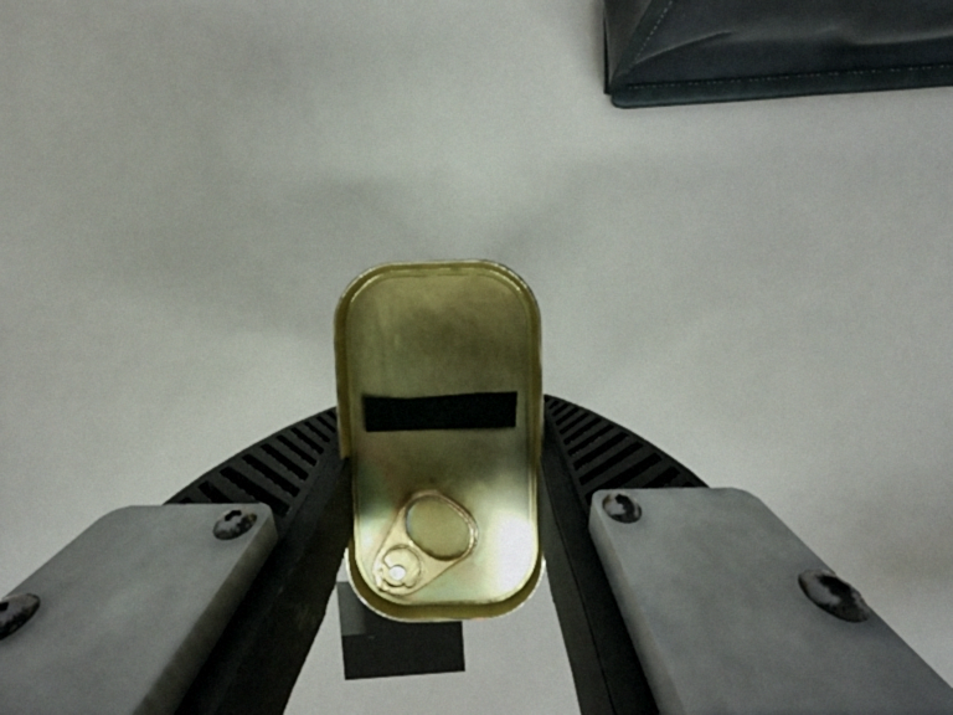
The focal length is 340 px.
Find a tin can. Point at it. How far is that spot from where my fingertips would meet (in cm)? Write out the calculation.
Where the fingertips would meet: at (450, 422), depth: about 12.9 cm
Tin can: at (397, 329), depth: about 9.4 cm
Ahead = object depth - fingertip depth = 9.4 - 12.9 = -3.5 cm
Right of the fingertips: about -1.2 cm
Down from the fingertips: about -3.2 cm
Total distance = sqrt(ahead^2 + right^2 + down^2) = sqrt((-3.5)^2 + (-1.2)^2 + (-3.2)^2) = 4.9 cm
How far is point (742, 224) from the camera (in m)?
0.182
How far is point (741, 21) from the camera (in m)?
0.143
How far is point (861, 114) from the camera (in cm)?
17.9
